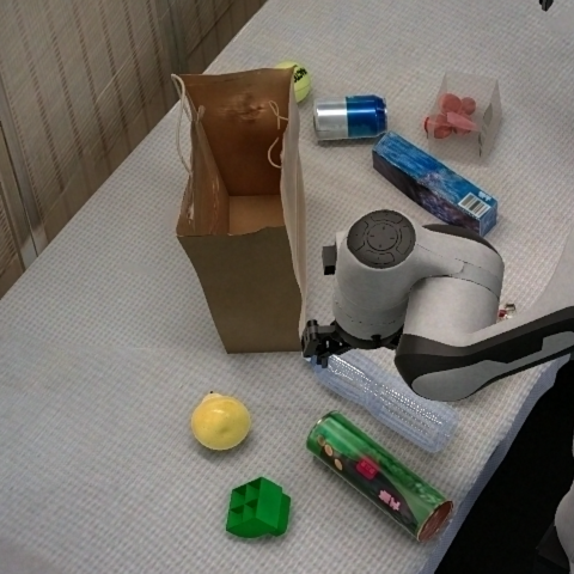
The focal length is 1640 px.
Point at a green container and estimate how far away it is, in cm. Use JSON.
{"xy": [256, 510], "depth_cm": 205.6}
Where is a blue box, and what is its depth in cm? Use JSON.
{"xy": [476, 208], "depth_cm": 235.0}
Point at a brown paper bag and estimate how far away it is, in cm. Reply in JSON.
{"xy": [226, 199], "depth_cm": 240.5}
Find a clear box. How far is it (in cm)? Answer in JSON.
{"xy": [457, 99], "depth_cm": 243.5}
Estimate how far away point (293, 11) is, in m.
2.662
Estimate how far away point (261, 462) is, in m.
2.162
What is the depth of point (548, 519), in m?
2.749
